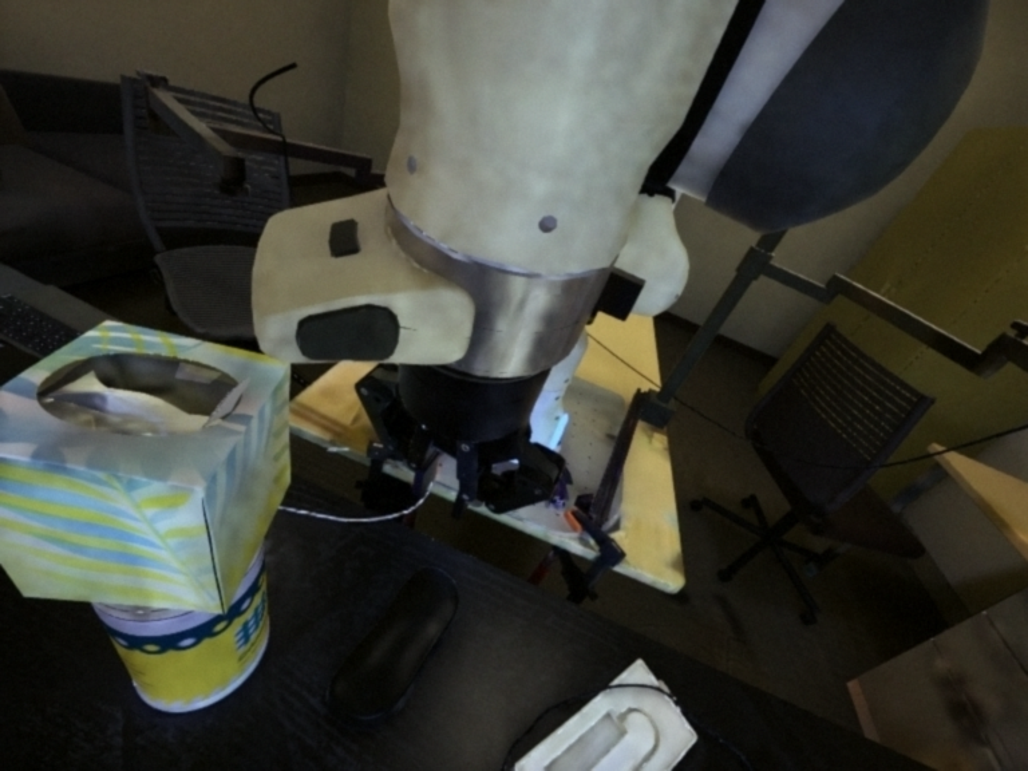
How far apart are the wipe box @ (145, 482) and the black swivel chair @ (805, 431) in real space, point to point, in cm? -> 166.6 cm
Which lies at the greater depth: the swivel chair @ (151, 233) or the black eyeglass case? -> That's the swivel chair.
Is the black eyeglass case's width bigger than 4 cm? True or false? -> True
